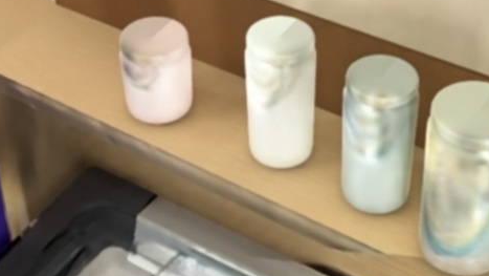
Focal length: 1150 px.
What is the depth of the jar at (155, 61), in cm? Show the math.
Real size ≈ 12.5 cm
Endpoints: (150, 16), (162, 122)
Size in pixels = √((162 − 150)² + (122 − 16)²) = 107 px
Depth = focal length × real size / size in pixels = 1150 × 12.5 / 107 = 134.3 cm
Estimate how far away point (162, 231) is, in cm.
161.9
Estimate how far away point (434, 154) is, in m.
1.088
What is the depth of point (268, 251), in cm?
157.4
